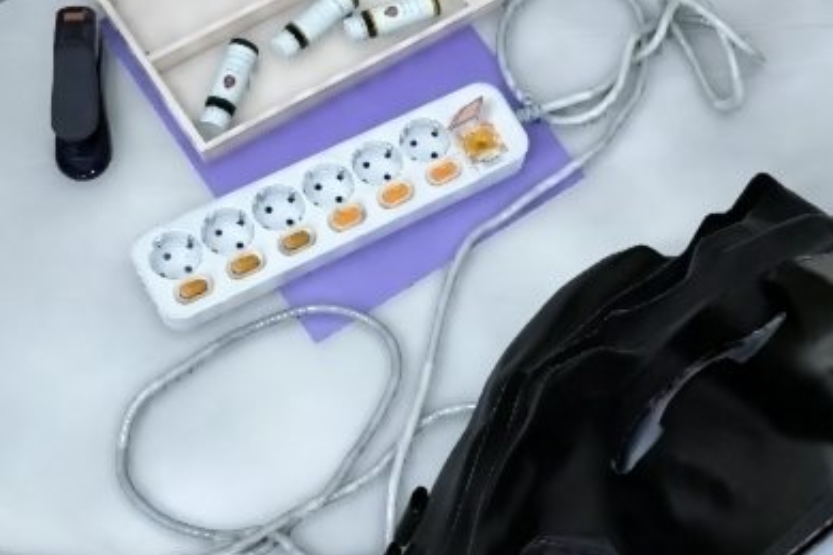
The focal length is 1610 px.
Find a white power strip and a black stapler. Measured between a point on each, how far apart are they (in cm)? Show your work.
White power strip: pixel (197, 280), depth ≈ 119.7 cm
Black stapler: pixel (84, 62), depth ≈ 123.0 cm
Gap across the image ≈ 19.2 cm
Depth gap = 123.0 - 119.7 = 3.3 cm
Distance = sqrt(gap across the image^2 + depth gap^2) = sqrt(19.2^2 + 3.3^2) = 19.5 cm
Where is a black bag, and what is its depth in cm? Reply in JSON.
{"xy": [603, 477], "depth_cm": 88.4}
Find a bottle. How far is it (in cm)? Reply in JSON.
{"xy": [233, 84], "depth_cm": 127.7}
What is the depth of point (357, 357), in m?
1.240
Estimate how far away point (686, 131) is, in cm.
136.0
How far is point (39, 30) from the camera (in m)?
1.298
